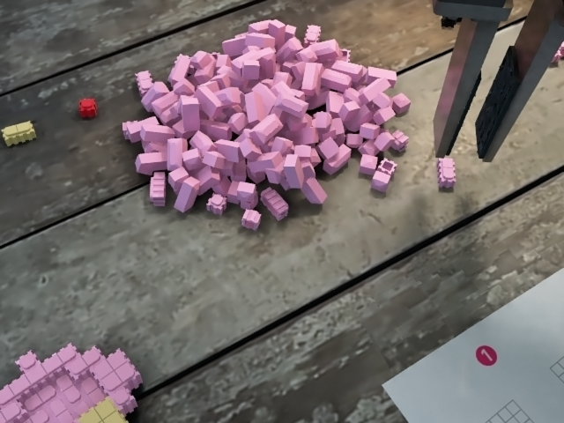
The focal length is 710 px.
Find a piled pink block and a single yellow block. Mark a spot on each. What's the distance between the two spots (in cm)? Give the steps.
Piled pink block: at (366, 133), depth ~ 36.2 cm
Single yellow block: at (19, 135), depth ~ 35.9 cm
Offset in the image plane ~ 17.6 cm
Depth offset = 36.2 - 35.9 = 0.3 cm
Distance = sqrt(offset in the image plane**2 + depth offset**2) = sqrt(17.6**2 + 0.3**2) = 17.6 cm
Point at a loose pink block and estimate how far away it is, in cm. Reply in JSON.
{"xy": [444, 163], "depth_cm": 36.2}
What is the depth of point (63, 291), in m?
0.320
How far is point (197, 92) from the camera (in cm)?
35.3
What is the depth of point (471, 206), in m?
0.358
